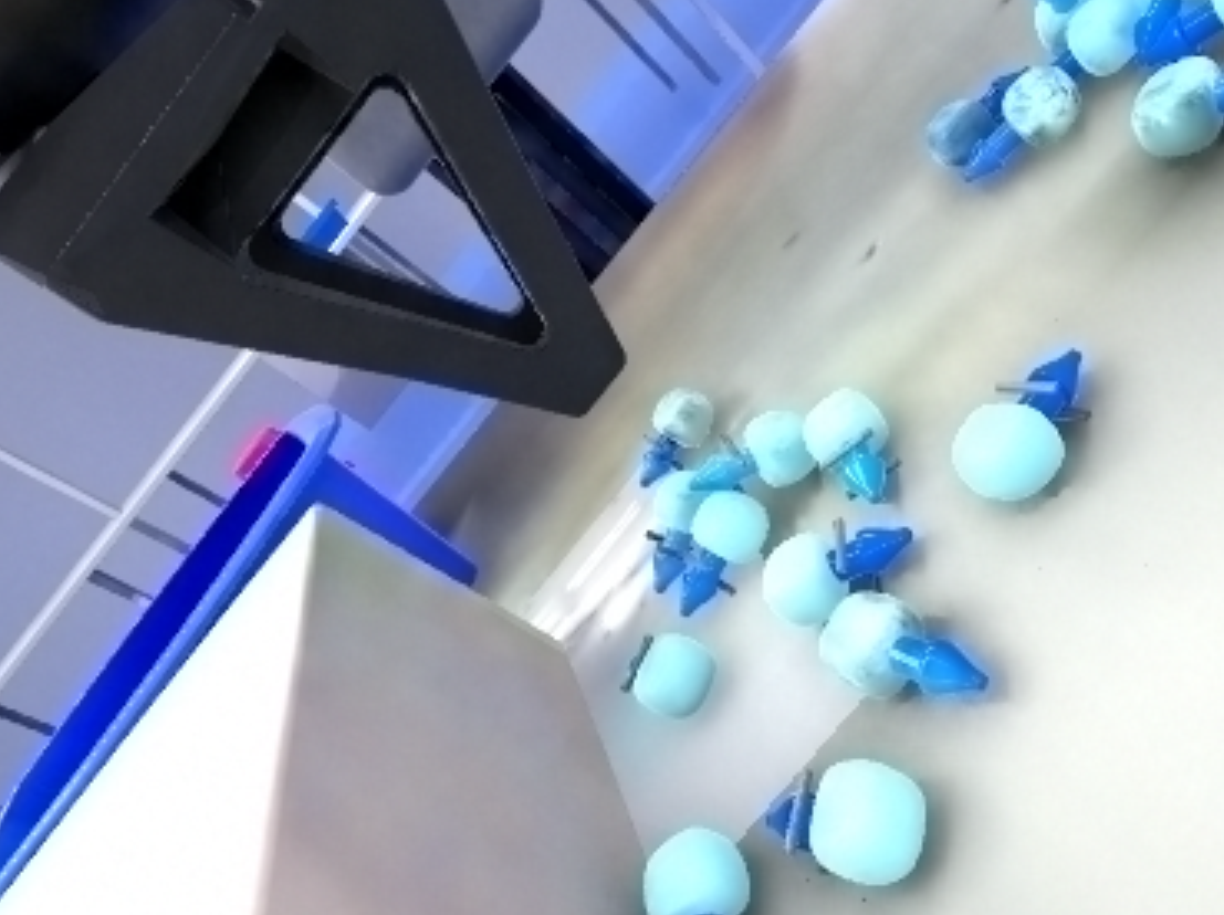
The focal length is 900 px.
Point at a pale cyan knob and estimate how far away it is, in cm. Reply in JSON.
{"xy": [877, 820], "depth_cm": 9.5}
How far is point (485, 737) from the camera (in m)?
0.13
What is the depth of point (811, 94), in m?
0.28
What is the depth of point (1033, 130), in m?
0.16
